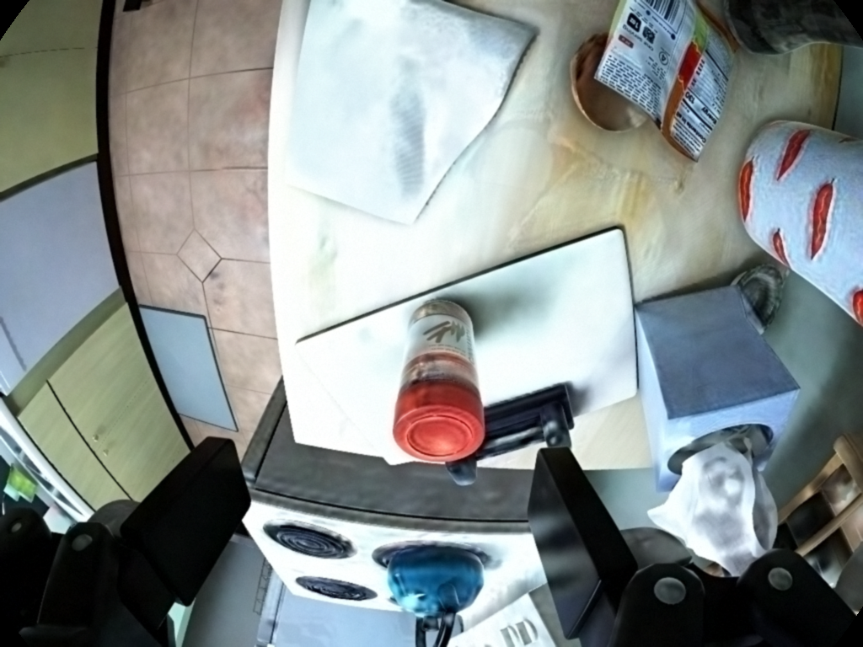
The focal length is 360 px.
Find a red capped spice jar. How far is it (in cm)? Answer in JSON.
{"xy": [431, 358], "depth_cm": 21.9}
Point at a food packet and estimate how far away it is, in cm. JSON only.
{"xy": [640, 52], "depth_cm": 14.3}
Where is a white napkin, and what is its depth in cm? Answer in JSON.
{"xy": [350, 133], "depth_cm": 21.2}
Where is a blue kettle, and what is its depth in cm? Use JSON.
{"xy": [419, 587], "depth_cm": 48.8}
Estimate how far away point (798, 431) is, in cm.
21.9
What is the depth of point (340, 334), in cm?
30.4
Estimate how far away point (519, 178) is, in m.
0.235
